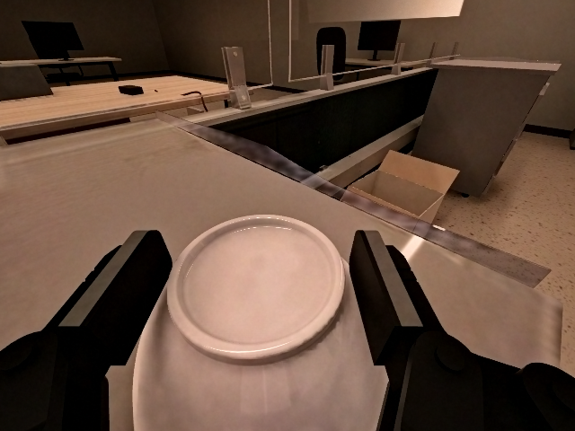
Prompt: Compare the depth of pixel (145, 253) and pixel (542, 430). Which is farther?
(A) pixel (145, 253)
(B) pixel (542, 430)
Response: (A)

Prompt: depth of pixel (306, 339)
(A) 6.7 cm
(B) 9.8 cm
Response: (A)

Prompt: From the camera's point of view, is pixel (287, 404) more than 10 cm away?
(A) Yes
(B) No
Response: (B)

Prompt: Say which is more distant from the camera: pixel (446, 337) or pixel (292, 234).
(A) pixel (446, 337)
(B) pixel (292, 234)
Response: (B)

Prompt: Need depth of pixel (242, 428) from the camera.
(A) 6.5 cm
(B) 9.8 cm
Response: (A)

